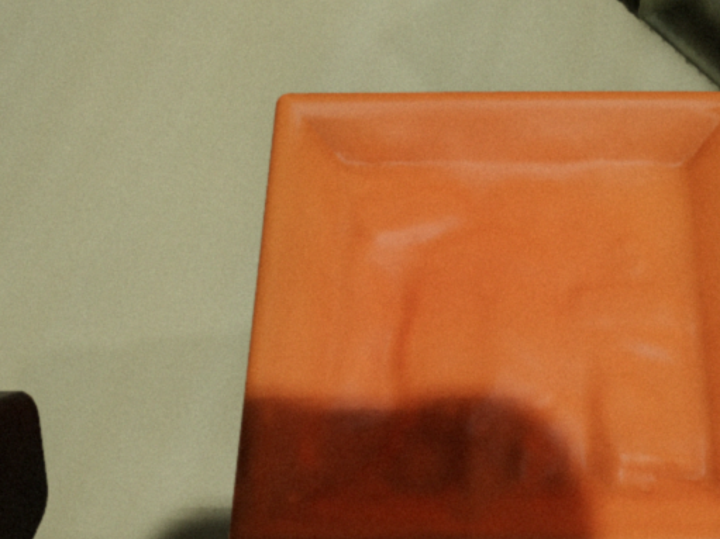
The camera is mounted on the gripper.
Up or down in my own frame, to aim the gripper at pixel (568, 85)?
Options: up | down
up
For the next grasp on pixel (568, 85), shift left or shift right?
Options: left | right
right
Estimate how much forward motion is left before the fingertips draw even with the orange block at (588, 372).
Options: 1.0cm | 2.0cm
2.0cm
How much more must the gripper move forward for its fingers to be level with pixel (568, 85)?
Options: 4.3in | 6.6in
4.3in
